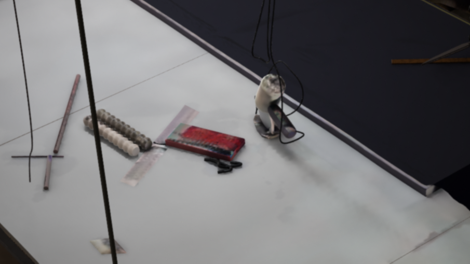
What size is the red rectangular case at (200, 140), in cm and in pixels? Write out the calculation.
Physical span: about 22.1 cm
Opposite edges: (170, 133), (239, 150)
Span in pixels = sqrt((239 - 170)^2 + (150 - 133)^2) = 71 px
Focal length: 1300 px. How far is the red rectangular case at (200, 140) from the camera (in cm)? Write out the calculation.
Depth = focal length * physical span / span in pixels = 1300 * 22.1 / 71 = 404.6 cm
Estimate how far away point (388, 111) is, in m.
3.894
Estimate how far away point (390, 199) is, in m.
3.591
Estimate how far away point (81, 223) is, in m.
3.574
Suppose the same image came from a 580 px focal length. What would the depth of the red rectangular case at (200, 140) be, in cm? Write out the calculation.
Depth = focal length * physical span / span in pixels = 580 * 22.1 / 71 = 180.5 cm
